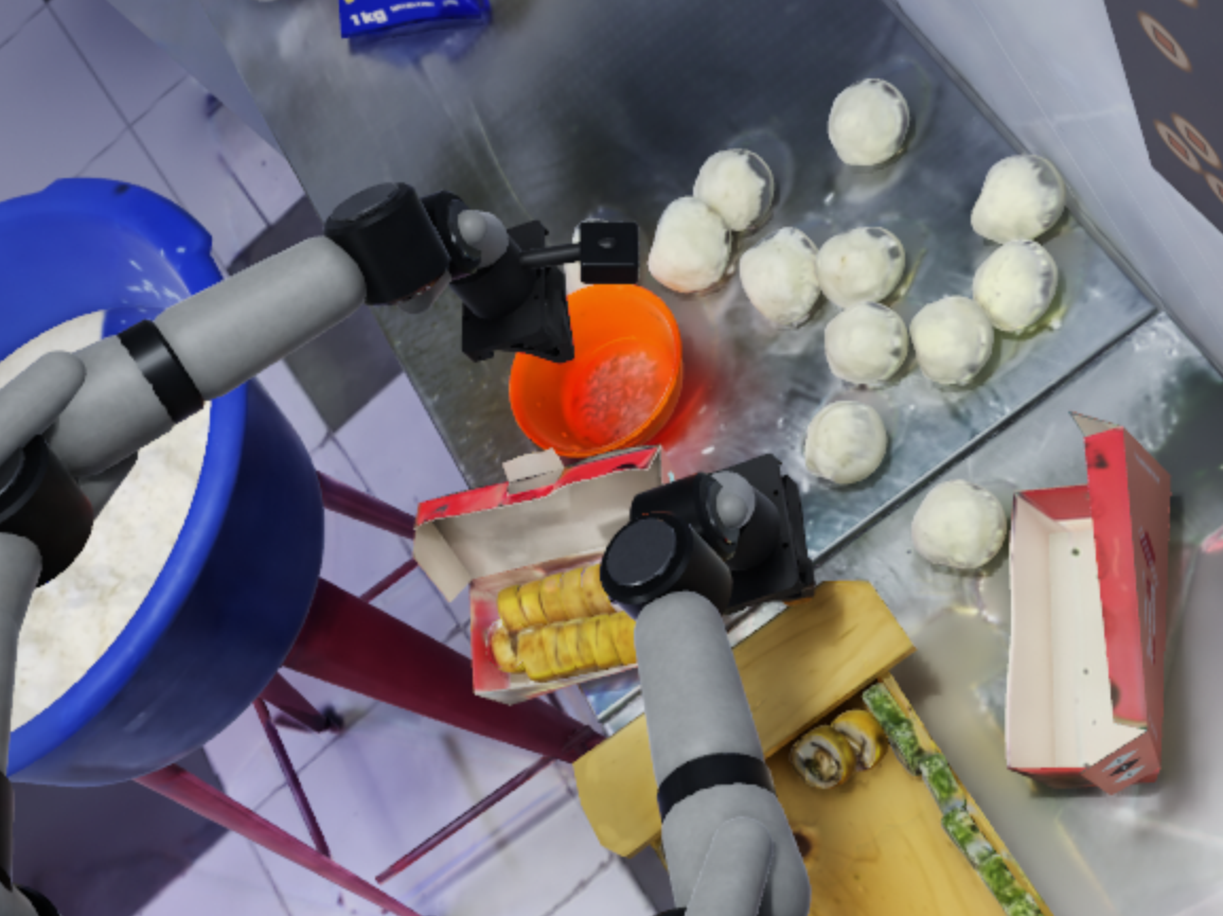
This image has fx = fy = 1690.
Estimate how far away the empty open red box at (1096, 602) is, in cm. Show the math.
True span ≈ 11.5 cm
Edge pixels: (1011, 600), (1165, 605)
Apparent span = sqrt((1165 - 1011)^2 + (605 - 600)^2) = 154 px
Depth = focal length * true span / apparent span = 1690 * 11.5 / 154 = 126.2 cm
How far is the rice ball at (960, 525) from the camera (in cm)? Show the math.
True span ≈ 7.1 cm
Edge pixels: (916, 511), (1004, 540)
Apparent span = sqrt((1004 - 916)^2 + (540 - 511)^2) = 93 px
Depth = focal length * true span / apparent span = 1690 * 7.1 / 93 = 129.0 cm
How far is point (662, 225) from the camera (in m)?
1.490
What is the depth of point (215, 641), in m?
1.534
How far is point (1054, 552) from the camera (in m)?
1.311
